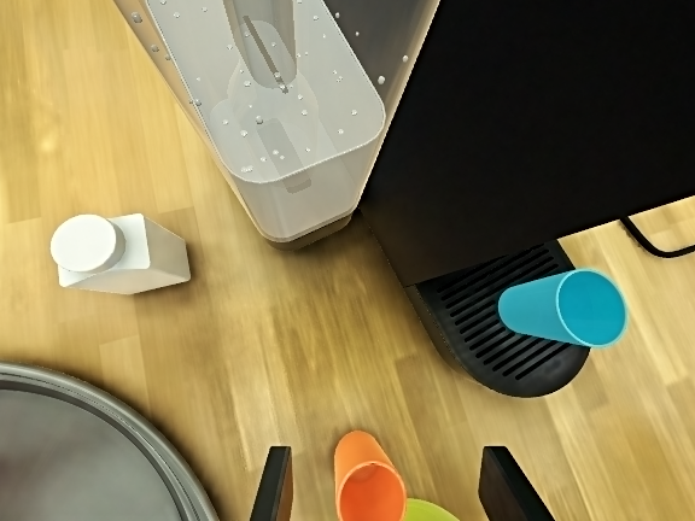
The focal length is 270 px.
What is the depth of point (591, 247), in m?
0.247
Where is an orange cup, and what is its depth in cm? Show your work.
Position in the image: (385, 496)
Edges: (335, 475), (400, 475)
Size in pixels = 400 - 335 = 65 px
Actual size ≈ 3.6 cm
Depth = focal length × actual size / size in pixels = 270 × 3.6 / 65 = 15.0 cm
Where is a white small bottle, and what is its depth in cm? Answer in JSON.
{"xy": [145, 271], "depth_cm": 15.8}
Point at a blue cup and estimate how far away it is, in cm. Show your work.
Position in the image: (548, 299)
Edges: (562, 272), (562, 341)
Size in pixels = 341 - 272 = 69 px
Actual size ≈ 3.7 cm
Depth = focal length × actual size / size in pixels = 270 × 3.7 / 69 = 14.5 cm
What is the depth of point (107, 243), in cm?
14.1
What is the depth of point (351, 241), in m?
0.225
